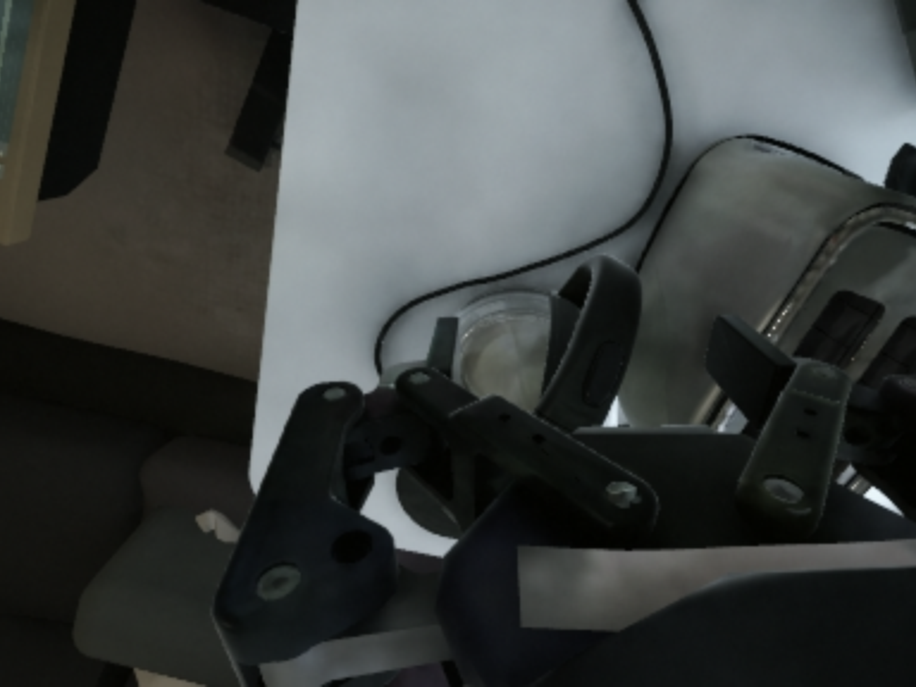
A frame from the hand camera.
The planar move that aligns the end effector with pixel (695, 5) is 5 in to the right and 6 in up.
The planar move that aligns the end effector with pixel (421, 36) is 3 in to the left and 5 in up.
The along-axis distance from the fingertips to pixel (626, 285) works out to 5 in.
